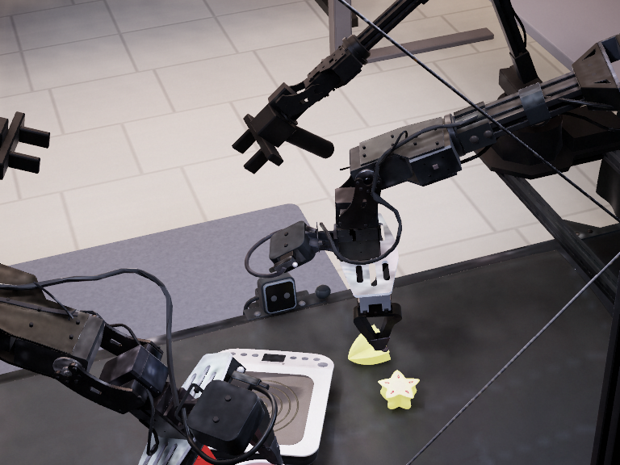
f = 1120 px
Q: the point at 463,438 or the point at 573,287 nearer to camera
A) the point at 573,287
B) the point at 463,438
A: B
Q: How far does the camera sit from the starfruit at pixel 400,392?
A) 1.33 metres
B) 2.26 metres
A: A
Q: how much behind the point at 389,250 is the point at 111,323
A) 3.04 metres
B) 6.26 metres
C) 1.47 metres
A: C
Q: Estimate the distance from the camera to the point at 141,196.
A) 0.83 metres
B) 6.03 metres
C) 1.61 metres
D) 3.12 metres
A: D
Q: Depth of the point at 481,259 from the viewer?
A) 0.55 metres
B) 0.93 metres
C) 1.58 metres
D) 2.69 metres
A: C
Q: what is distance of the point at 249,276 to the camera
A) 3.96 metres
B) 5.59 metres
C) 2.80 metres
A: C
